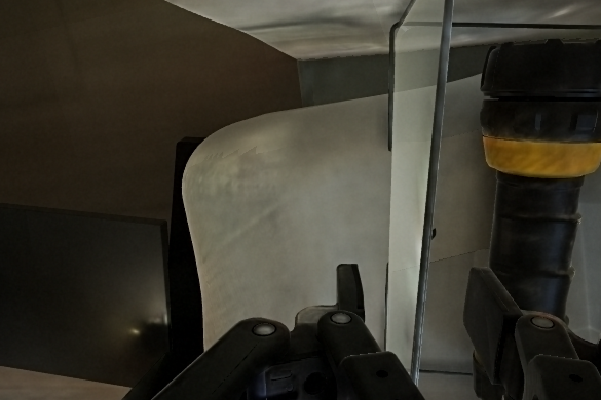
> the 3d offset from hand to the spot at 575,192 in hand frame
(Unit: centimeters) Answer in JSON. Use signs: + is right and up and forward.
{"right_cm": 9.9, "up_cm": 1.2, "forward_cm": 8.7}
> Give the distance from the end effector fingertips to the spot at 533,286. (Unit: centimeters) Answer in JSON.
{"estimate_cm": 11.9}
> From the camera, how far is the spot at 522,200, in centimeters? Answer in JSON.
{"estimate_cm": 25.3}
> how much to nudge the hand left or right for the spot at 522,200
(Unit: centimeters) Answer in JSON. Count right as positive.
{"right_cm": 7.3}
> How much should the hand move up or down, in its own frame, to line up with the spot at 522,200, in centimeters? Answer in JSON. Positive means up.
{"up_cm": 0.7}
